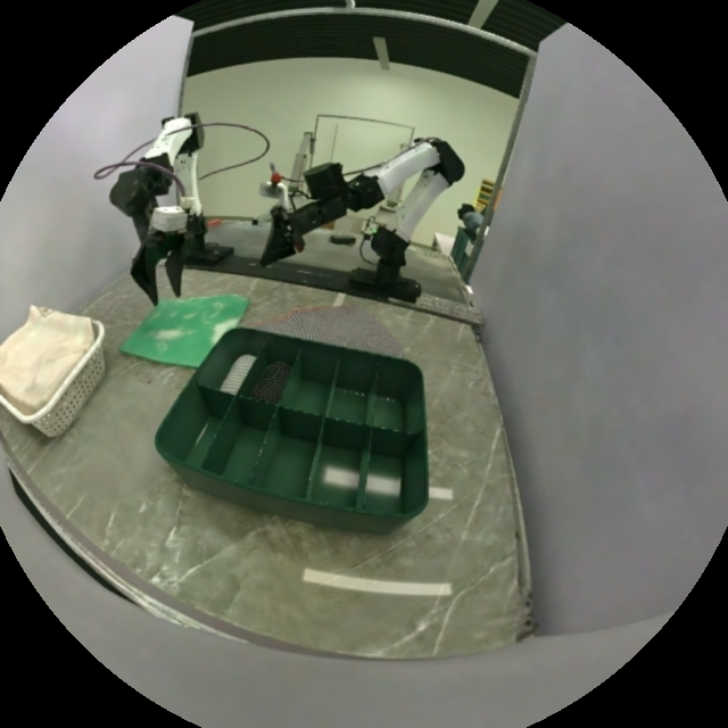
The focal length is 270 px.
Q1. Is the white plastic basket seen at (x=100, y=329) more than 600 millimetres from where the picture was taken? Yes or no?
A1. no

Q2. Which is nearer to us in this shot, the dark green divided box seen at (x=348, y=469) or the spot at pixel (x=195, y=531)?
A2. the spot at pixel (x=195, y=531)

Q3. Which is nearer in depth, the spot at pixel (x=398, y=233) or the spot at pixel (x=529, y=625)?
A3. the spot at pixel (x=529, y=625)

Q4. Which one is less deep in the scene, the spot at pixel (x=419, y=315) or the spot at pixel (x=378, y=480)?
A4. the spot at pixel (x=378, y=480)

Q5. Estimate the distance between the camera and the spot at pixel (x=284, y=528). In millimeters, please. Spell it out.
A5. two hundred seventy-six millimetres

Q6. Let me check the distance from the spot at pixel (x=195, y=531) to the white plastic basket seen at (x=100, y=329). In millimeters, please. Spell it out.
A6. three hundred eighty-eight millimetres

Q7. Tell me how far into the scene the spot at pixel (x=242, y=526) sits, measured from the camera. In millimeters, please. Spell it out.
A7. two hundred sixty-five millimetres

